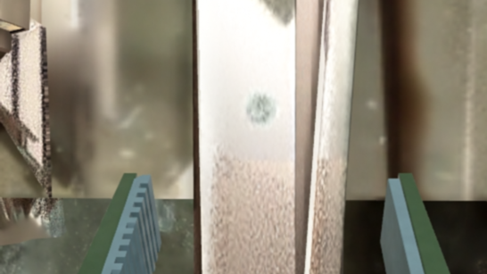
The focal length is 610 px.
With 2 cm more along my pointing direction, would I still be short of the short metal profile at (x=232, y=69)? Reply YES or NO.
Answer: YES.
Estimate the left/right move needed to align the gripper with the short metal profile at (x=232, y=69).
Answer: Left 1.1 cm.
How far ahead along the tool axis is pixel (x=338, y=98) from the TCP?
Answer: Approximately 3.5 cm.
What's the lateral misalignment of pixel (x=338, y=98) relative to the jaws?
Answer: Right 2.1 cm.
